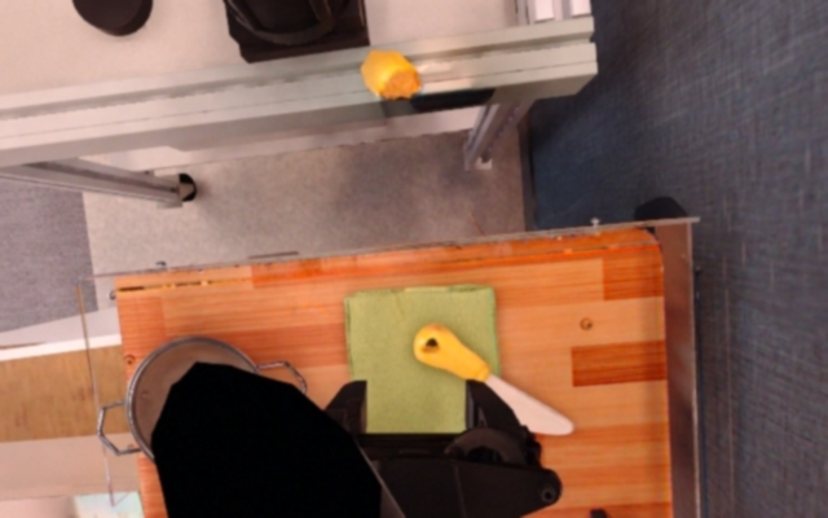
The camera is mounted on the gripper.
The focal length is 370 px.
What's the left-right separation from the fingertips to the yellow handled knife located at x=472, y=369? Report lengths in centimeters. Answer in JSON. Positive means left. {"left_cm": -3.8}
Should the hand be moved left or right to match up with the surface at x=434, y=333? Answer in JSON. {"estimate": "right"}
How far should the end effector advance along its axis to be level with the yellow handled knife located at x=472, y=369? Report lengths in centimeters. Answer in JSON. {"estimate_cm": 5.4}
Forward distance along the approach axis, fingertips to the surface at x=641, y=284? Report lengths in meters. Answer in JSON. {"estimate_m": 0.069}
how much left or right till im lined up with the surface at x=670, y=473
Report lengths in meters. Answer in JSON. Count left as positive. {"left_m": -0.183}
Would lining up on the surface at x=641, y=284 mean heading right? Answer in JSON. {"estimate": true}
